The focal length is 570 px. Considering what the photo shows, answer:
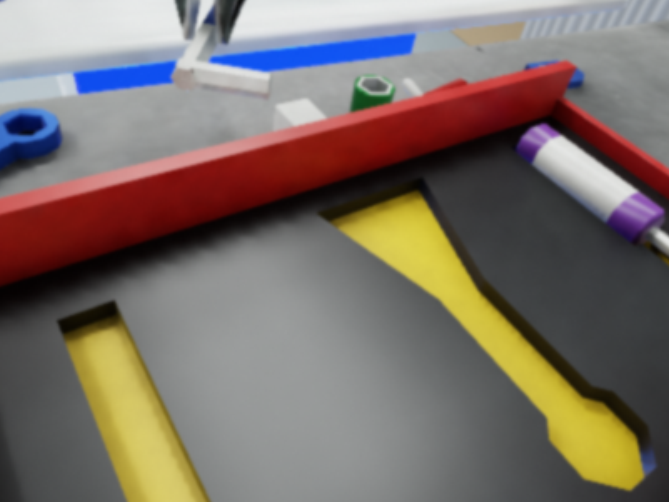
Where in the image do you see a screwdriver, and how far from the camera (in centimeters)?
(628, 215), 19.4 centimeters

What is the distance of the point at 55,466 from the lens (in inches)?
4.73

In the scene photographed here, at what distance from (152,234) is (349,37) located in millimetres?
323

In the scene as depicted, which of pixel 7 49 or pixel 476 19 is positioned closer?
pixel 7 49

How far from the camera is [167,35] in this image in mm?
379

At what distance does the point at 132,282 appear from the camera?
15.4cm

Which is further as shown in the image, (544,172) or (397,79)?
(397,79)

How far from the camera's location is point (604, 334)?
0.164 m

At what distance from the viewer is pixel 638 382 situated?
154 mm

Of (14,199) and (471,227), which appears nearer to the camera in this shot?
(14,199)

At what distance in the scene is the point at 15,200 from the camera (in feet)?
0.452

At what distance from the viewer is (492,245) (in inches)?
7.21

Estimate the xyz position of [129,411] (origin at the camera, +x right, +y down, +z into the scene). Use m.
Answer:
(-0.047, 0.037, 0.136)

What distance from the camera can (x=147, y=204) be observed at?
0.513 feet

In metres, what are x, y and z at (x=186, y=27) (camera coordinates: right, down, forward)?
(-0.066, -0.099, 0.253)

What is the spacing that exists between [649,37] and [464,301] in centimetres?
46.5

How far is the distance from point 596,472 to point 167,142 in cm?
25.0

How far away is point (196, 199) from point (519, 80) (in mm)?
133
